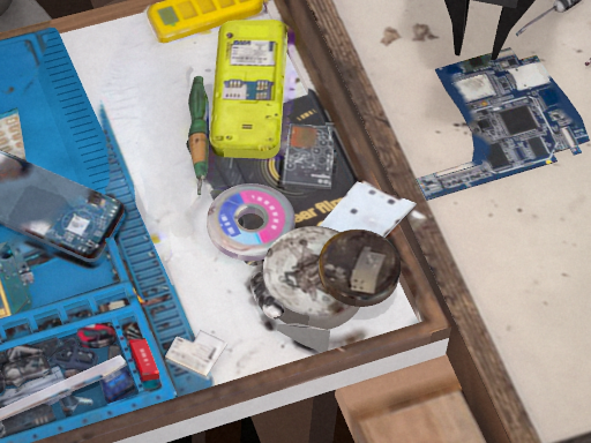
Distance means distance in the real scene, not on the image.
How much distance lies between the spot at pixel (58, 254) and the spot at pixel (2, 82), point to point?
0.5 ft
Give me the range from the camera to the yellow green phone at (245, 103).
4.3 ft
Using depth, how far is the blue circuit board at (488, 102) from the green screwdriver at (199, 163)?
0.7 ft
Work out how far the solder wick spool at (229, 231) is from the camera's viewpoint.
4.1 ft
